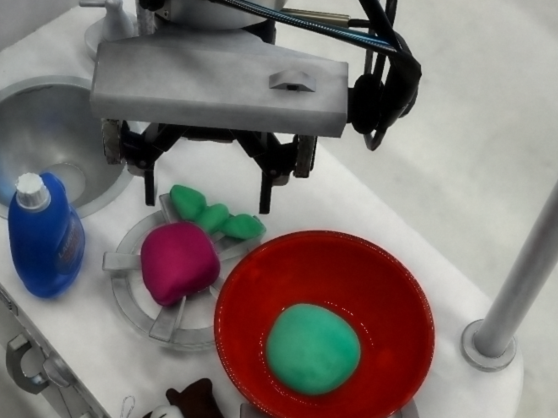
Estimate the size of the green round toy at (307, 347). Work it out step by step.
Real span ~ 6.8 cm
Edges: (272, 325), (352, 375)
Span in pixels = sqrt((352 - 272)**2 + (375 - 325)**2) = 94 px
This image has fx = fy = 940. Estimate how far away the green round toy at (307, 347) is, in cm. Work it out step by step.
Distance = focal length * real span / span in pixels = 940 * 6.8 / 94 = 68.0 cm
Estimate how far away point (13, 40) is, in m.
0.909
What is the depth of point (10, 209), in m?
0.704
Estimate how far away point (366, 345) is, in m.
0.726
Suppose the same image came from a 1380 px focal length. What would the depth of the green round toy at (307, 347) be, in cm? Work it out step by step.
Distance = focal length * real span / span in pixels = 1380 * 6.8 / 94 = 99.8 cm
